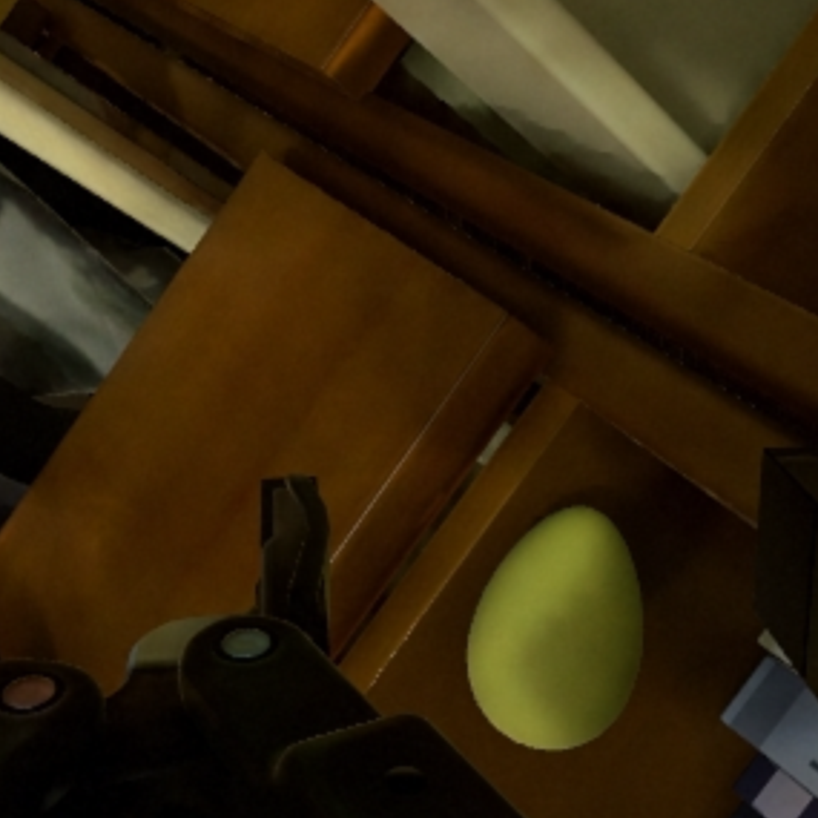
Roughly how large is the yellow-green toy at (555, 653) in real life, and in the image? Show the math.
Real size ≈ 4.9 cm
Edge pixels: (555, 513), (555, 748)
Apparent size = 748 − 513 = 235 px
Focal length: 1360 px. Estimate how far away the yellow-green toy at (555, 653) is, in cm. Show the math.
Distance from the camera = focal length × real size ÷ apparent size = 1360 × 4.9 ÷ 235 = 28.4 cm
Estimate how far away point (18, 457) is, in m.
0.404
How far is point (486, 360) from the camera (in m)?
0.295
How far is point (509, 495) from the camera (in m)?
0.297
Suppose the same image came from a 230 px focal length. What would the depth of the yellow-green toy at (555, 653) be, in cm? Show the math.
Distance from the camera = focal length × real size ÷ apparent size = 230 × 4.9 ÷ 235 = 4.8 cm
